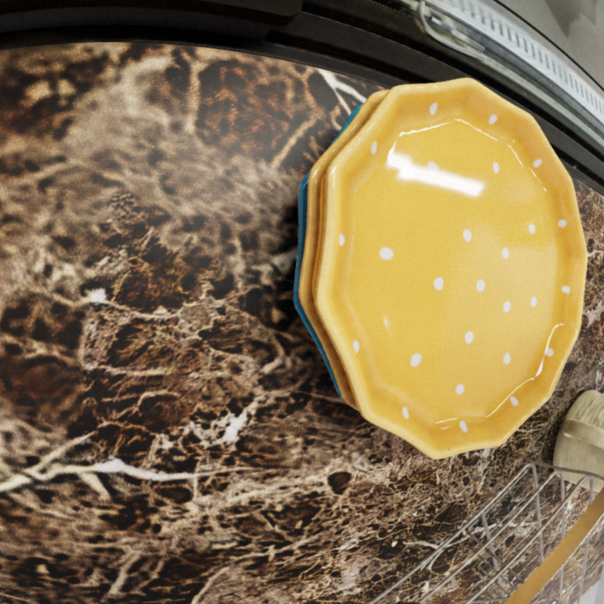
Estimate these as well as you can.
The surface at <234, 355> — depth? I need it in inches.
~7.4in.

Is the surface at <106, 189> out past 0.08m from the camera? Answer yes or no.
Yes.

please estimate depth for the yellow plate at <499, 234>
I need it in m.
~0.193m.

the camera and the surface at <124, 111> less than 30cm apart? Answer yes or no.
Yes.

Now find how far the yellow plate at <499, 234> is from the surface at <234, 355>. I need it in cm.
~15.7cm.

